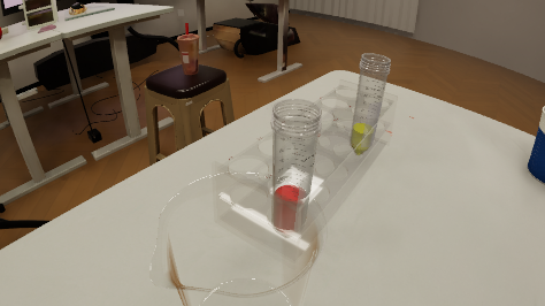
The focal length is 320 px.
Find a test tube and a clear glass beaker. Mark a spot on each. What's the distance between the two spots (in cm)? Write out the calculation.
Test tube: at (294, 146), depth ≈ 18.6 cm
Clear glass beaker: at (235, 222), depth ≈ 18.6 cm
Difference in the image plane ≈ 5.8 cm
Depth difference = 18.6 - 18.6 = 0.0 cm
Total distance = √(difference in the image plane² + depth difference²) = √(5.8² + 0.0²) = 5.8 cm
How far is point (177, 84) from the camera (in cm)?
120.5
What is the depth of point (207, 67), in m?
1.377
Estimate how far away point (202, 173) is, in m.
0.333
